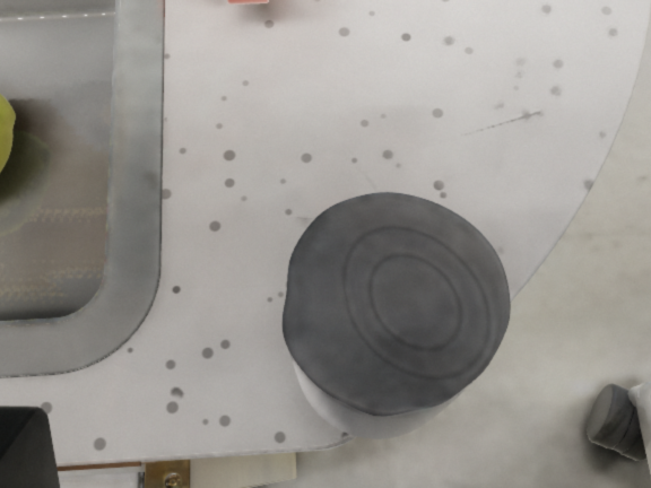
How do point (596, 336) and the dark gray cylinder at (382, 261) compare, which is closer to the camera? The dark gray cylinder at (382, 261) is in front.
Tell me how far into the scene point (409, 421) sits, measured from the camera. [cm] Looks like 13.9cm.
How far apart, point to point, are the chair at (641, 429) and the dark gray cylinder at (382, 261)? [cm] 61.2cm or so.
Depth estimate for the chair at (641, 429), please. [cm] That's 64.9cm.
